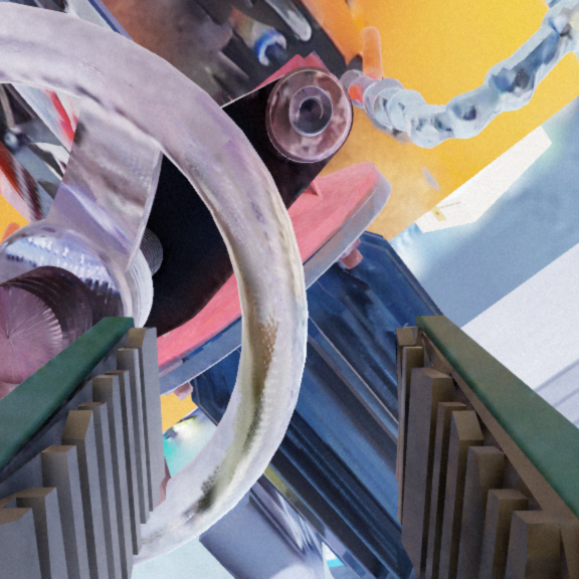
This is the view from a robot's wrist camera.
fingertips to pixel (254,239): 1.3in.
